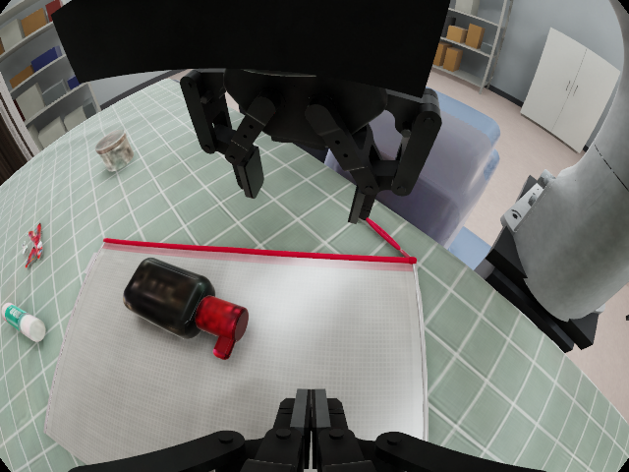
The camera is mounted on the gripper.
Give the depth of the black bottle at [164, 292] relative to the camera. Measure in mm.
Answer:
181 millimeters.
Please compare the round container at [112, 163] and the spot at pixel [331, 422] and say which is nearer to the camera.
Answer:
The spot at pixel [331, 422].
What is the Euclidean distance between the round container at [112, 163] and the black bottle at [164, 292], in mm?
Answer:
285 millimeters.
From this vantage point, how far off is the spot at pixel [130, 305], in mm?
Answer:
175 millimeters.
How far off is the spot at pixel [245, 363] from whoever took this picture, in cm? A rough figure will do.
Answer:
18 centimeters.
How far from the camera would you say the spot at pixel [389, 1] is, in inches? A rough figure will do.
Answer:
1 inch.
